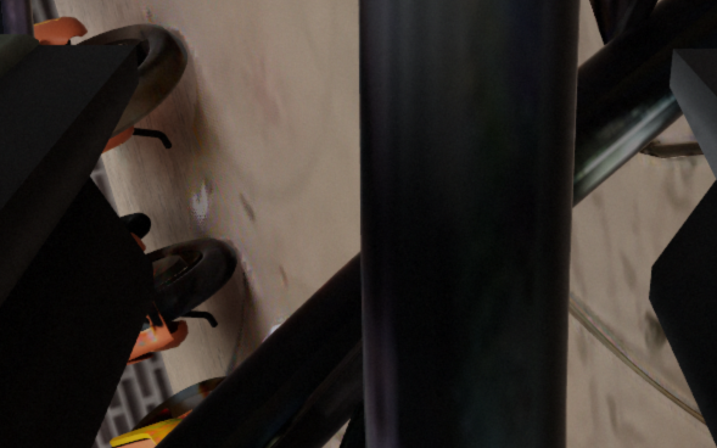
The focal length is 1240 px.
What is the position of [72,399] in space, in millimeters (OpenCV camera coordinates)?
(-18, 11, 80)

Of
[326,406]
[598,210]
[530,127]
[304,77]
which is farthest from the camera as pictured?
[304,77]

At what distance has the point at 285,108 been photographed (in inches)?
77.07

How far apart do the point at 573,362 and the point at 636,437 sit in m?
0.110

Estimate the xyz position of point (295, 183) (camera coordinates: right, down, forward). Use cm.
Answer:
(-10.3, -6.6, 203.8)

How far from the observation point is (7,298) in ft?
0.259

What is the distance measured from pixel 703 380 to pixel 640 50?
11.65 inches

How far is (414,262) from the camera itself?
4.02 inches

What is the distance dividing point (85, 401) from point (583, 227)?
1.053 metres

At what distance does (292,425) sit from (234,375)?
2.5 cm

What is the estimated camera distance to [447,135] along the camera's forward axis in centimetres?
9.9

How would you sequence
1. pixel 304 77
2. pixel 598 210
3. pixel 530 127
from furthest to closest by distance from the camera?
pixel 304 77 → pixel 598 210 → pixel 530 127

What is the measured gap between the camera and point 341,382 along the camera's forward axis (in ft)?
1.069

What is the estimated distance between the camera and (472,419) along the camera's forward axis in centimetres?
10.4

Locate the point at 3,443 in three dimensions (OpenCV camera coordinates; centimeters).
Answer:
(-2.0, 1.2, 7.0)

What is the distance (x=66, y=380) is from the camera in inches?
3.16

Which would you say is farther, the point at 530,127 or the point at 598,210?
the point at 598,210

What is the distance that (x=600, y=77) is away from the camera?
365 millimetres

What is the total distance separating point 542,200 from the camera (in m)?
0.101

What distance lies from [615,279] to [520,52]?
1.010 m

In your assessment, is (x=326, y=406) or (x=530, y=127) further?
(x=326, y=406)

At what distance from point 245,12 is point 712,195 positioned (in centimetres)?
195.6
